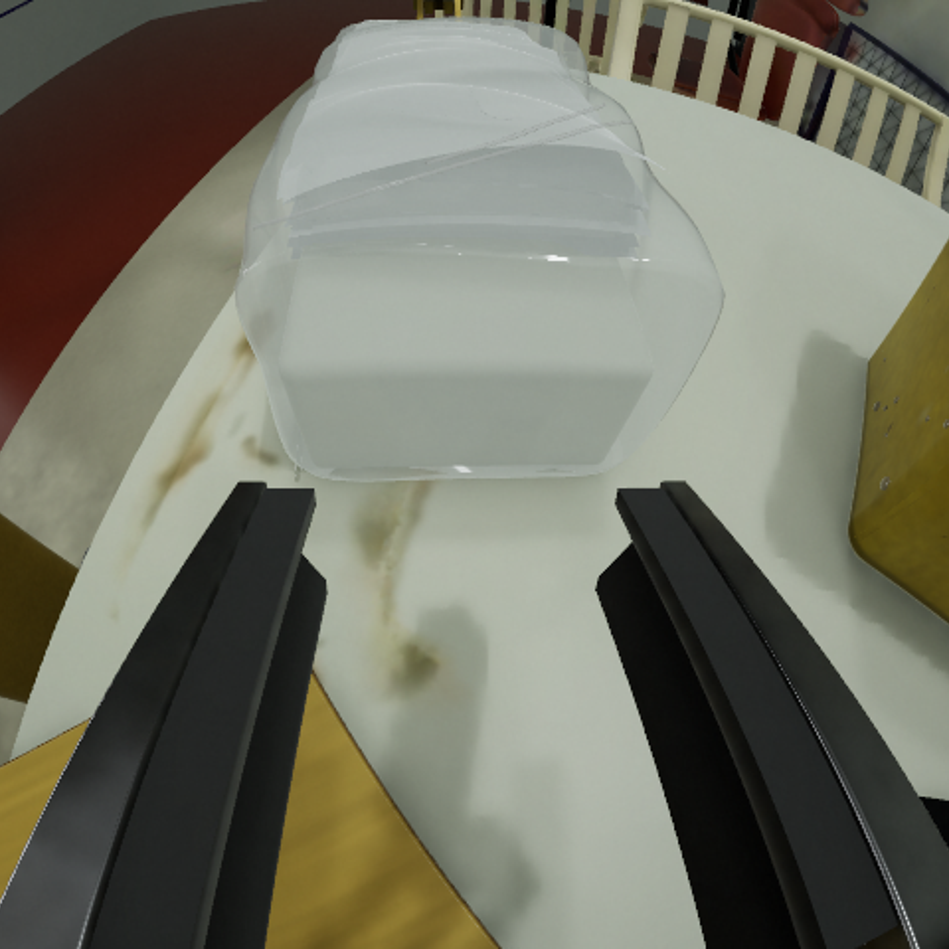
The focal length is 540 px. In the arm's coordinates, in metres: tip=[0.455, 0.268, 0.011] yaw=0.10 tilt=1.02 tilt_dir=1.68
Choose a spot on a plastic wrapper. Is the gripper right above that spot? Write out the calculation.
Plastic wrapper: pixel (370, 246)
Going straight down, the gripper lands at: (449, 633)
Error right in the picture ≈ -0.016 m
Error up in the picture ≈ 0.048 m
Picture right, in the arm's axes = (cos(yaw), sin(yaw)) = (cos(0.10), sin(0.10)) = (0.995, 0.100)
Picture up, in the arm's axes = (-sin(yaw), cos(yaw)) = (-0.100, 0.995)
Move = error right × picture right + error up × picture up = -0.016 × (0.995, 0.100) + 0.048 × (-0.100, 0.995) = (-0.021, 0.046) m
New position = tip + move = (0.455, 0.268) + (-0.021, 0.046) = (0.434, 0.314) m
Length of the move = √((-0.021)² + 0.046²) = 0.051 m
Lined up (within 0.02 m)? 0.051 ≥ 0.02, so no
